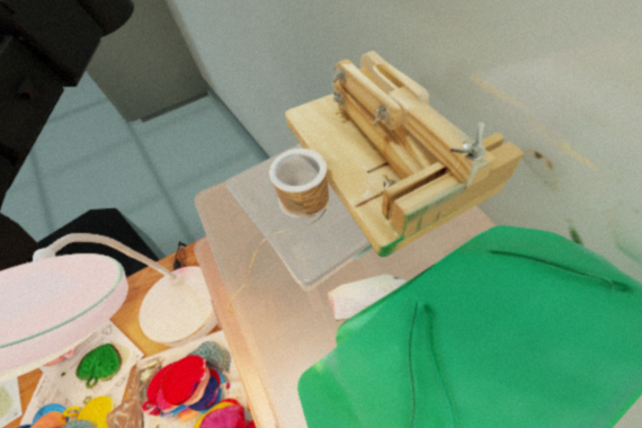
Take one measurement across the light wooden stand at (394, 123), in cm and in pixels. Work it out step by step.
True size ≈ 17.4 cm
Opposite edges: (351, 62), (458, 214)
Apparent size = √((458 − 351)² + (214 − 62)²) = 186 px
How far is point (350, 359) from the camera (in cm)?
21.8
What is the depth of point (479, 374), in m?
0.217
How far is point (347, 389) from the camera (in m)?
0.211
